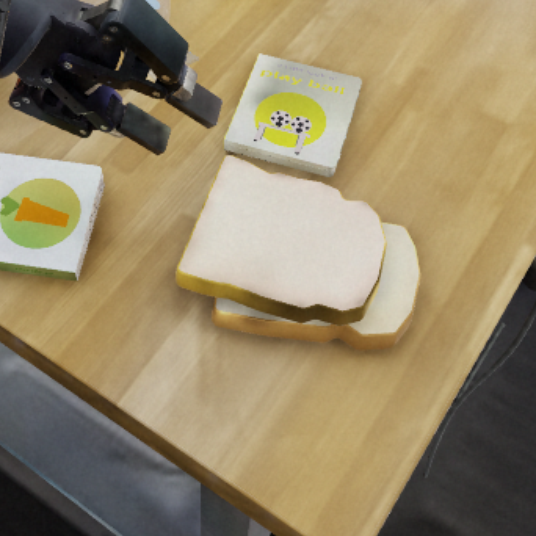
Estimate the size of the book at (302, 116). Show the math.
Real size ≈ 9.0 cm
Opposite edges: (239, 100), (347, 128)
Size in pixels = √((347 − 239)² + (128 − 100)²) = 112 px
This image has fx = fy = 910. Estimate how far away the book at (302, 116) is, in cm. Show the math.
Depth = focal length × real size / size in pixels = 910 × 9.0 / 112 = 73.1 cm
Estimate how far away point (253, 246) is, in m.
0.625
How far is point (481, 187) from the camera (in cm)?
70.7
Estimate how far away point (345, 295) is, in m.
0.603
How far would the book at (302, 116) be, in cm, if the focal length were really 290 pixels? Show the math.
Depth = focal length × real size / size in pixels = 290 × 9.0 / 112 = 23.3 cm
